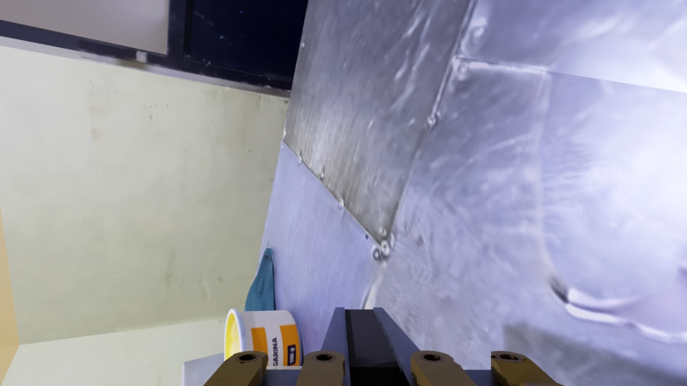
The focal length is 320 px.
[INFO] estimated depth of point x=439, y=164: 0.253 metres
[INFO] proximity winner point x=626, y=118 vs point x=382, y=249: Point x=626, y=118
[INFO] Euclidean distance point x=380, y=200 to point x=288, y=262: 0.272 metres
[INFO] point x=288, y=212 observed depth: 0.544 metres
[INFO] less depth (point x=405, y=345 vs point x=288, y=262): Point x=405, y=345
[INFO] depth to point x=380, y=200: 0.319 metres
